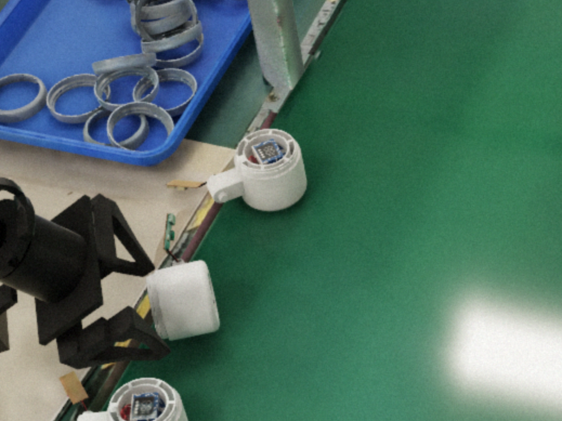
the loose ring at (101, 79) camera range (feet) ... 5.3
the point at (291, 233) z distance from camera (feet) ... 4.9
measured distance the white module at (190, 312) to the point at (78, 141) (feet) ... 0.8
